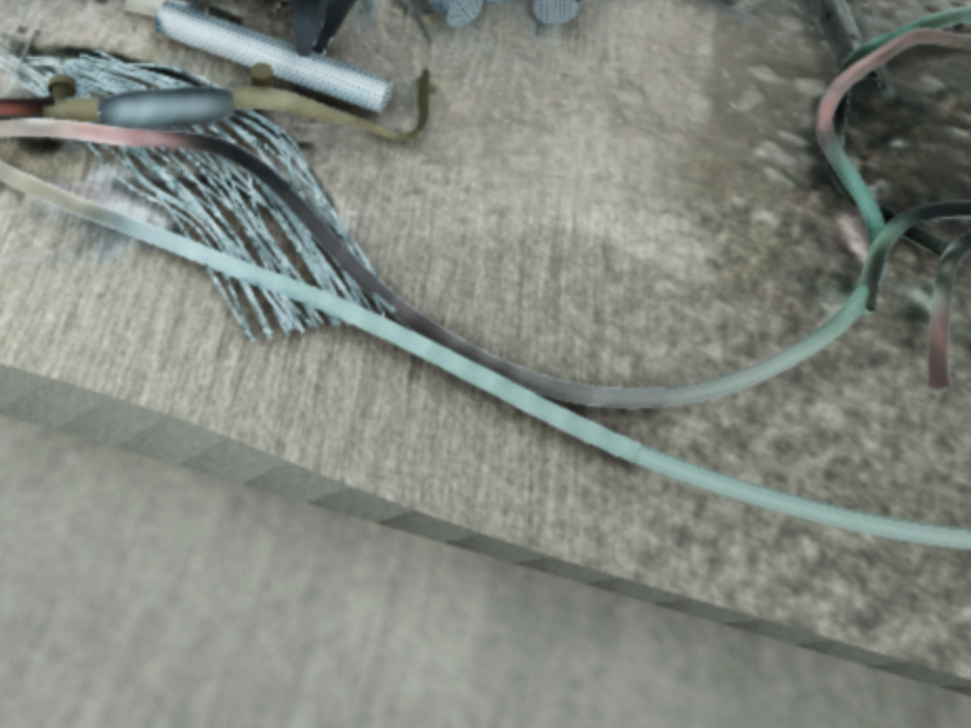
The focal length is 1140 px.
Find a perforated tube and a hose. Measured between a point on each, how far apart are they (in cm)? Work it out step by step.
Perforated tube: at (307, 70), depth ~ 105.9 cm
Hose: at (53, 198), depth ~ 96.2 cm
Offset in the image plane ~ 24.7 cm
Depth offset = 105.9 - 96.2 = 9.7 cm
Straight-line distance = sqrt(offset in the image plane**2 + depth offset**2) = sqrt(24.7**2 + 9.7**2) = 26.5 cm
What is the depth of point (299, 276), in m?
0.936
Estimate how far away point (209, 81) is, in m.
1.063
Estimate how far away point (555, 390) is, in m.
0.880
